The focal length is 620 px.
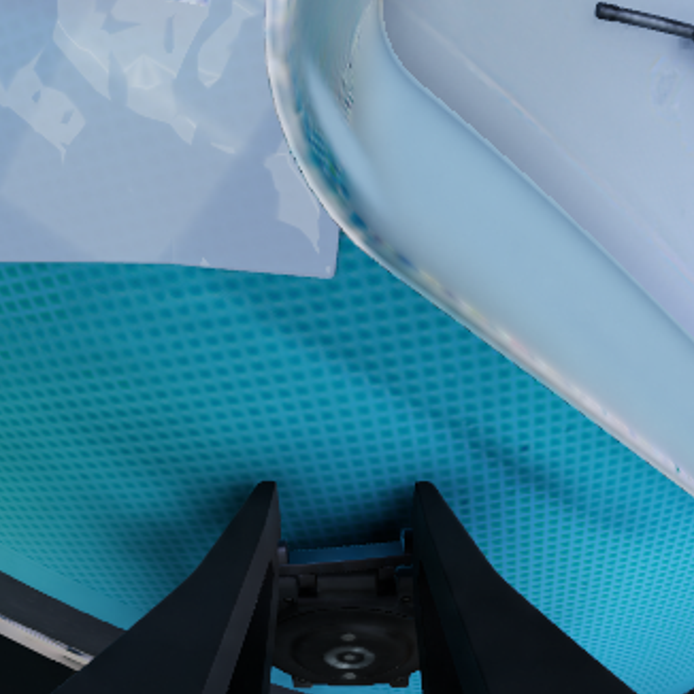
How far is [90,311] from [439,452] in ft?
0.22

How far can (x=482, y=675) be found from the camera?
62 mm

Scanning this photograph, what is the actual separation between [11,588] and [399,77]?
0.16 metres

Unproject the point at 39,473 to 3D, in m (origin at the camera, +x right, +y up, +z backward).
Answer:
(-0.064, -0.028, -0.119)

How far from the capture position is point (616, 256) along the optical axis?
8.7 cm

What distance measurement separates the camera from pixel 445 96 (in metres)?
0.07

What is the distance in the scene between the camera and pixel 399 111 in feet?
0.20

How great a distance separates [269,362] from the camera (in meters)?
0.10

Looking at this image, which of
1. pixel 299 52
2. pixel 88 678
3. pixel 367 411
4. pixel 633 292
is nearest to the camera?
pixel 299 52

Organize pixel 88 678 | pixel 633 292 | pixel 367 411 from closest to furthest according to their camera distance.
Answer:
pixel 88 678 → pixel 633 292 → pixel 367 411

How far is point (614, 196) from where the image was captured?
3.22 inches

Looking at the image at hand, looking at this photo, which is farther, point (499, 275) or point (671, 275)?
point (671, 275)

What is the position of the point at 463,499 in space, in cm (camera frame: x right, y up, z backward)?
(2.3, -3.0, -12.0)

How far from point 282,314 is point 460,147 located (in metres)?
0.04

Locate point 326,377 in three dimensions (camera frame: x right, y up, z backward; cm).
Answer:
(-0.3, -0.5, -10.3)

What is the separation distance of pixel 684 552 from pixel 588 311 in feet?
0.35

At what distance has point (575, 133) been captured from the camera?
0.251 feet

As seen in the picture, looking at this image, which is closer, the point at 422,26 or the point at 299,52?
the point at 299,52

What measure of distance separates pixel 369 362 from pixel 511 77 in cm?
5.0

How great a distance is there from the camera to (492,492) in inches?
4.70

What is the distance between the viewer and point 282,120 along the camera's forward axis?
0.04 meters
